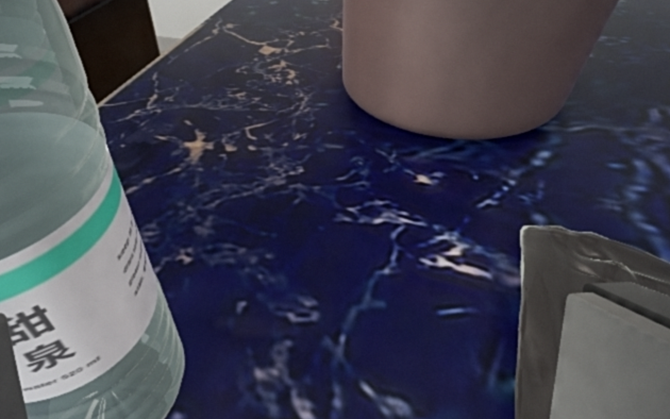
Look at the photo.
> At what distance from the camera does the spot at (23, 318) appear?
about 8.7cm
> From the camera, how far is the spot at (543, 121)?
about 32.5cm
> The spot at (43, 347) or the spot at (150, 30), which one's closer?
the spot at (43, 347)
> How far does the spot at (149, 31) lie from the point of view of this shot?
about 50.3cm
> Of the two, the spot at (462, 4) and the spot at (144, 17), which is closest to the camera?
the spot at (462, 4)
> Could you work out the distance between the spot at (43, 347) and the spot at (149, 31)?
about 48.5cm
